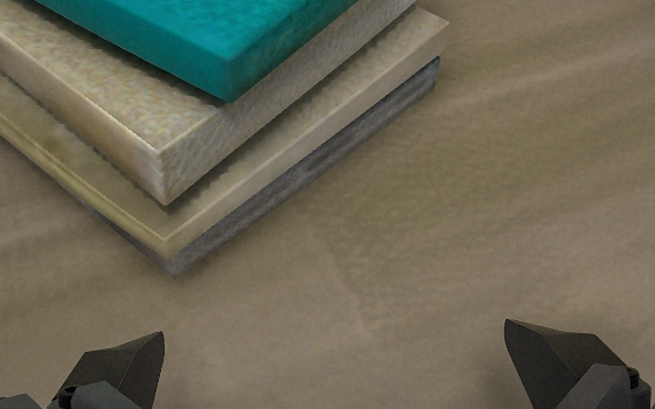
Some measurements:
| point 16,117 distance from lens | 11.6 in |
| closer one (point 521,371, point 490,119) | Point 521,371 |
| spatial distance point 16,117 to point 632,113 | 9.4 in |
